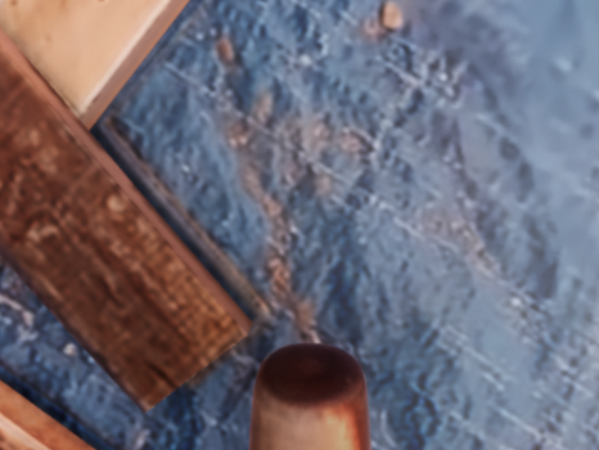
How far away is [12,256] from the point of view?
144 mm

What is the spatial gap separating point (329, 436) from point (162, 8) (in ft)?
0.48

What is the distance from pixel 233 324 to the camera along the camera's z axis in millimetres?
141

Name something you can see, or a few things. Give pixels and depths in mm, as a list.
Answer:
- chisel (288, 441): 94 mm
- pale wood strip (77, 27): 139 mm
- dark weathered slat (79, 217): 139 mm

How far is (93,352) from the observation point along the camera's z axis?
0.482ft

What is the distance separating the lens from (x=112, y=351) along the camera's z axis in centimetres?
14.6

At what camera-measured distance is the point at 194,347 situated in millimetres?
143

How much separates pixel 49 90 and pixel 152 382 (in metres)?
0.11

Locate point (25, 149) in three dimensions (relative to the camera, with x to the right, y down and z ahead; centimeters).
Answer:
(-9.5, -2.7, 13.7)

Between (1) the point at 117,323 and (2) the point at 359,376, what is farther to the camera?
(1) the point at 117,323

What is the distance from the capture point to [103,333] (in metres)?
0.14

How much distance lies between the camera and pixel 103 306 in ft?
0.47

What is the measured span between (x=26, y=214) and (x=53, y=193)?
0.040ft

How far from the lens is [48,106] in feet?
0.44

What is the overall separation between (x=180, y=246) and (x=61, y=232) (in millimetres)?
40

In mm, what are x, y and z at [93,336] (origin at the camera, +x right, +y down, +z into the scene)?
(-72, 38, 146)
